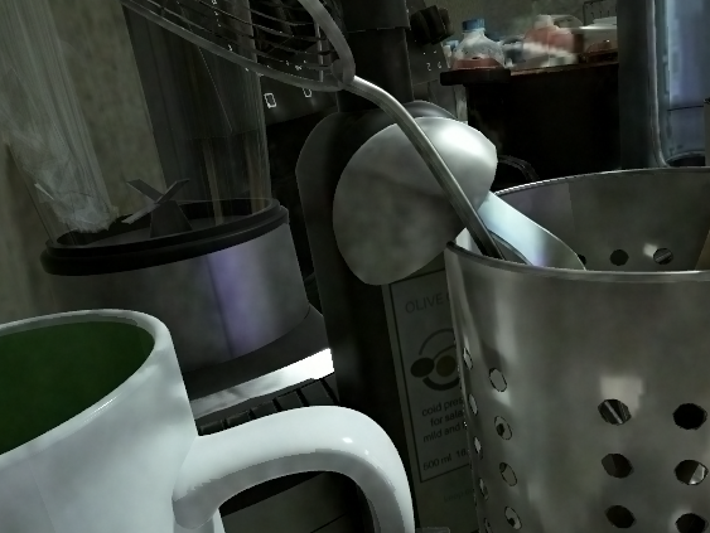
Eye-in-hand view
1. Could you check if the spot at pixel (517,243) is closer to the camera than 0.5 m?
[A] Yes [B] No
[A] Yes
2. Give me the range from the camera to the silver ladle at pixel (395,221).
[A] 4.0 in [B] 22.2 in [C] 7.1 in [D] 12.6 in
[C] 7.1 in
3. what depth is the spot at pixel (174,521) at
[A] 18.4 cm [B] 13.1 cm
[B] 13.1 cm
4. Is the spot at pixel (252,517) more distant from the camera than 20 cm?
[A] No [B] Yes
[B] Yes
